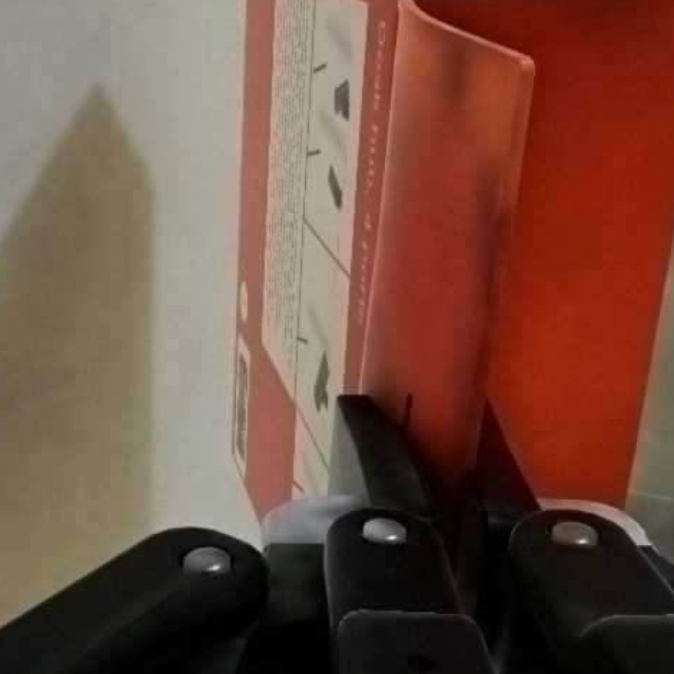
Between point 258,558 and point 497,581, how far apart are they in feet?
0.102

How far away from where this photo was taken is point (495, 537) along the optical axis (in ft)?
0.448

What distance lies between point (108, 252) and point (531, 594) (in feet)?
0.688

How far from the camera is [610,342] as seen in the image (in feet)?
0.615

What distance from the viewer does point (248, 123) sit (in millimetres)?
268

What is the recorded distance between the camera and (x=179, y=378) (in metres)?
0.370

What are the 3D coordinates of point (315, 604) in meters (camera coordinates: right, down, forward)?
(-0.002, 0.027, 0.124)

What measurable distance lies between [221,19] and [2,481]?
0.151 meters

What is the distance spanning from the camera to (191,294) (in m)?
0.368

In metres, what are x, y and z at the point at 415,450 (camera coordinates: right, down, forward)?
(0.010, 0.014, 0.155)

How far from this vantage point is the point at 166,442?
0.369 m

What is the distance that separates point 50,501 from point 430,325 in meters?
0.178

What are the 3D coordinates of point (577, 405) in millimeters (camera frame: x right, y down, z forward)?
(35, 10, 190)

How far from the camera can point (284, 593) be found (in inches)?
4.95

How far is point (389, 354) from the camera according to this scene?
0.160m

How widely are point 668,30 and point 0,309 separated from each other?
153mm

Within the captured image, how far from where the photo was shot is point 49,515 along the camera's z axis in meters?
0.303
